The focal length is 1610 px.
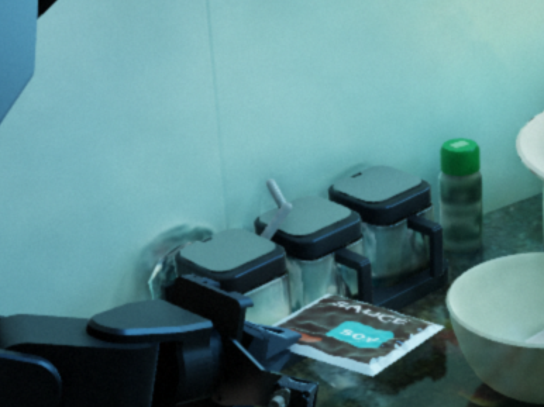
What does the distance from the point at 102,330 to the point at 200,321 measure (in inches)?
2.87

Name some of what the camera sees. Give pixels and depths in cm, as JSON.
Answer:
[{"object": "green capped bottle", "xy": [453, 197], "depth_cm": 151.1}, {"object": "sauce packet", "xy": [344, 338], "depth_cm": 119.7}]

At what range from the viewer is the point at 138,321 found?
105.9cm

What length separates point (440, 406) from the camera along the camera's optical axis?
1288 mm

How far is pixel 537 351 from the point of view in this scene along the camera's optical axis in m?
1.211

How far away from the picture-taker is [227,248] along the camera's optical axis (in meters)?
1.353

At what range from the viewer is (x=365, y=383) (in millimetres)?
1328

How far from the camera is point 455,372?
1.334 m

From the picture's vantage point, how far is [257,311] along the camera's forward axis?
4.372ft

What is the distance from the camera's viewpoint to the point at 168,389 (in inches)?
42.22

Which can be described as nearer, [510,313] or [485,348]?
[485,348]

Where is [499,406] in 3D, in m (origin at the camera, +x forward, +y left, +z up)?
(1.281, -0.182, -0.162)

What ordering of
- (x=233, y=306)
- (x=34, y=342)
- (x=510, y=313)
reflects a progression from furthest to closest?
(x=510, y=313) → (x=233, y=306) → (x=34, y=342)

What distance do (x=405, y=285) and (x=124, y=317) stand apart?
43.8cm

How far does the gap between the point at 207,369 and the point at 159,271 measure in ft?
1.032

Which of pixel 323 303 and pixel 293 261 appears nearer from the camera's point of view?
pixel 323 303

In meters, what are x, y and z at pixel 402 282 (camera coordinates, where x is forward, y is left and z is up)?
(1.450, -0.117, -0.071)

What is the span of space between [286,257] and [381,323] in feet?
0.567
